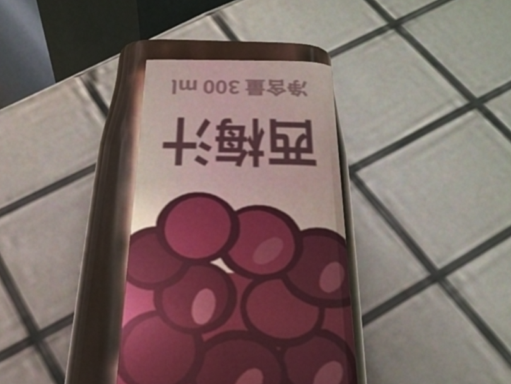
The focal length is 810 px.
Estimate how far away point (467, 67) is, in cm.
24.8
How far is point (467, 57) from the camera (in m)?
0.25
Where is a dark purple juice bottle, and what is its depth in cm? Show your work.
Position in the image: (249, 154)
Opposite edges: (84, 247), (355, 247)
Size in the image = 355 - 84 = 271 px
Real size ≈ 5.1 cm
Distance = focal length * real size / size in the image = 810 * 5.1 / 271 = 15.2 cm
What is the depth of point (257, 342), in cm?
13.9
